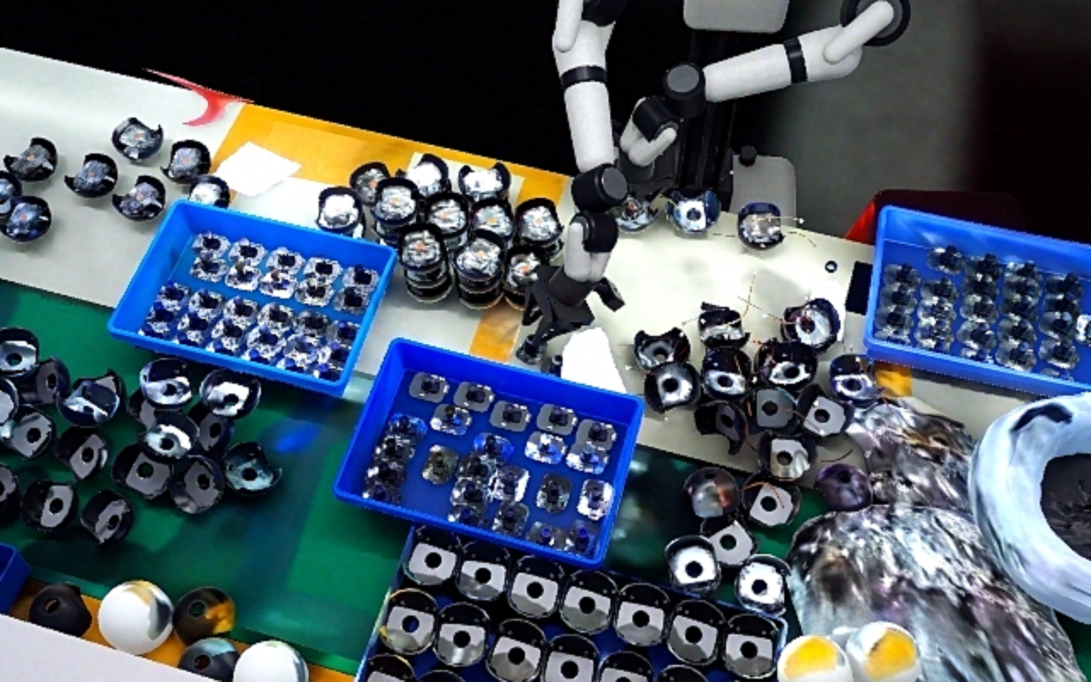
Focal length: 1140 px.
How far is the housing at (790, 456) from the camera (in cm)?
160.4
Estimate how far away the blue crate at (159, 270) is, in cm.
183.3
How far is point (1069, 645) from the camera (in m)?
1.518
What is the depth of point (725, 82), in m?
1.638
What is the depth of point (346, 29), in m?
3.151
